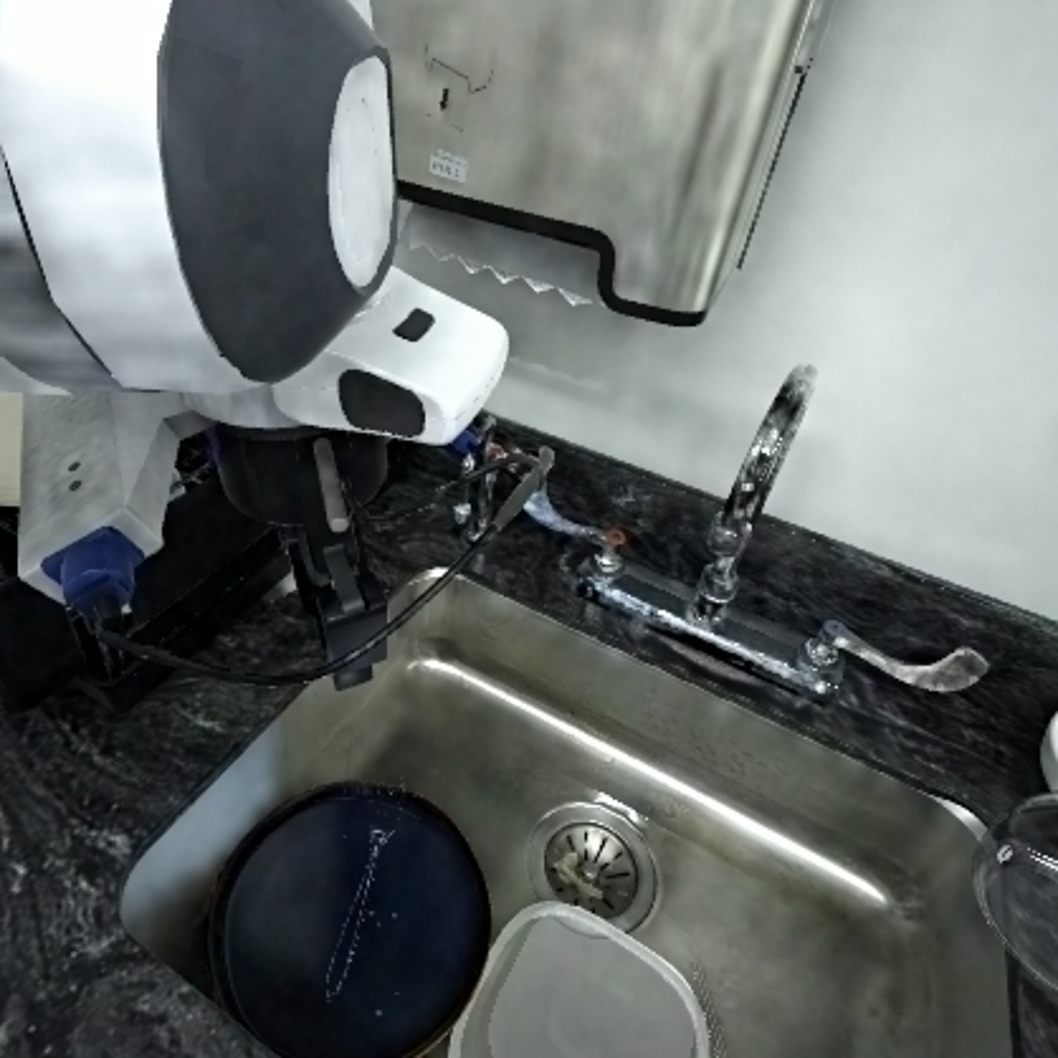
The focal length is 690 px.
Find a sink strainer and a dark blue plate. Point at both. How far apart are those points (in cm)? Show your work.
Sink strainer: at (606, 866), depth ≈ 64.3 cm
Dark blue plate: at (325, 851), depth ≈ 58.1 cm
Offset across the image ≈ 25.2 cm
Depth offset = 64.3 - 58.1 = 6.2 cm
Distance = sqrt(offset across the image^2 + depth offset^2) = sqrt(25.2^2 + 6.2^2) = 26.0 cm
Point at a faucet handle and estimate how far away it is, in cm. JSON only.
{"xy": [935, 679], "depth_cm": 54.4}
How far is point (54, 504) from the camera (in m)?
0.223
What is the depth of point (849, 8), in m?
0.442
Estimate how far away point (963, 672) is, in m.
0.527
